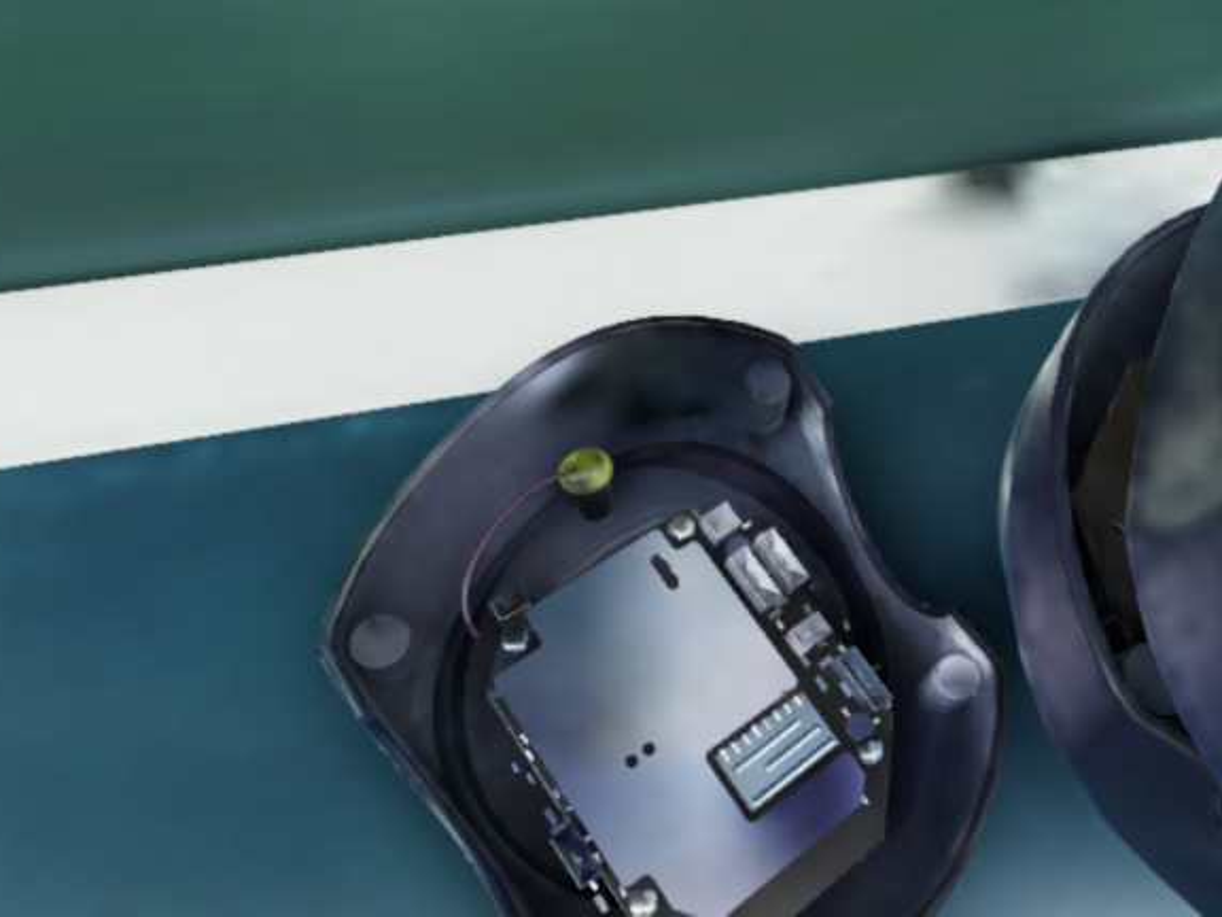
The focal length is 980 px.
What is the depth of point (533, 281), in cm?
21.2
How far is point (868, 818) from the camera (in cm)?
14.6
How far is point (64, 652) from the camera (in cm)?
17.2
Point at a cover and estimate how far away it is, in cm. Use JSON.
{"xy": [590, 737], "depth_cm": 14.2}
